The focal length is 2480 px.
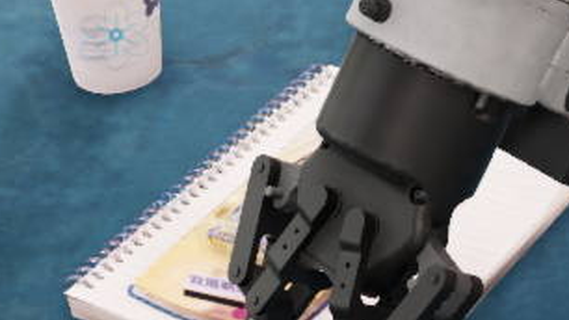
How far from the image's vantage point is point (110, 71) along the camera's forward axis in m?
1.408

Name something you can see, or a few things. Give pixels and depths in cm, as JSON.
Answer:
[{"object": "white paper cup", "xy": [119, 26], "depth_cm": 139.2}, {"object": "white spiral notebook", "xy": [129, 317], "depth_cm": 120.7}]

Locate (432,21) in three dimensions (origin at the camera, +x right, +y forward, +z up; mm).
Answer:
(60, 1012, 56)

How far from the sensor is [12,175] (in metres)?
1.354

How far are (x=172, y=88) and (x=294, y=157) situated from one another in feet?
0.441

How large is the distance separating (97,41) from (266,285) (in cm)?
35.1

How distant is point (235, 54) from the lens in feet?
4.728

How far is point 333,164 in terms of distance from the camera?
107.1cm

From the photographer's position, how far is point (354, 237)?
1.041 m

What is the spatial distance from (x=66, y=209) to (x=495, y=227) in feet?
0.766

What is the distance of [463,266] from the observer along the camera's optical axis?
122.2 cm

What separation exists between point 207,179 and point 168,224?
44 millimetres

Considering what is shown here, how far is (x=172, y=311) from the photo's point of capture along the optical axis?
1.206 metres

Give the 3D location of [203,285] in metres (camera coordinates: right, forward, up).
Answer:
(-0.040, 1.216, -0.062)

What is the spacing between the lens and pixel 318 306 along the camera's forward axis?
1.205 metres
